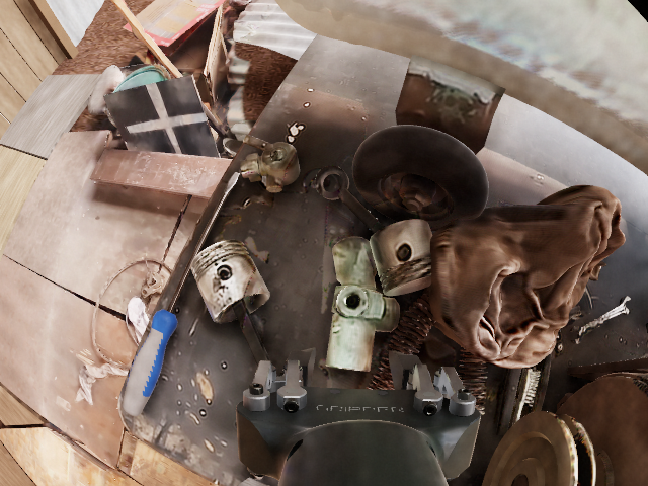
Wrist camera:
How far does the blue handled screwdriver at (142, 374) lie from the point of view of this shot?

24.0 centimetres

Distance, the green valve fitting at (373, 315) to the surface at (393, 406)?

13.3 centimetres

How far does the camera sit from the green valve fitting at (373, 315)?

24.9 centimetres

Which one is more in the foreground, the surface at (449, 163) or the silver piston at (227, 300)?

the surface at (449, 163)

From the viewpoint of this shot, is the brown rag at (522, 265) under 46 centimetres away? Return a boolean.

true

How far from the camera would you say the rusty ribbed tube at (409, 326) is?

25.3 centimetres

Tell me: the surface at (436, 123) or the surface at (393, 406), which is nearer the camera?

the surface at (393, 406)

